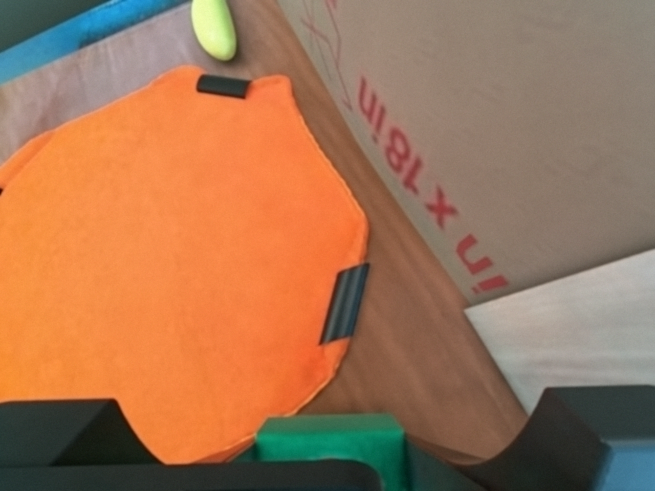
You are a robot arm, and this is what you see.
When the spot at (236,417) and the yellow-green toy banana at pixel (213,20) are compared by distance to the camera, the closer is the spot at (236,417).
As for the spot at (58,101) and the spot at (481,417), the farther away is the spot at (58,101).
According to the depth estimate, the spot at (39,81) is 28.3cm from the camera.
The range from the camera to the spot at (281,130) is 23.6cm.
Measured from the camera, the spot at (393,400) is 17.6cm away.
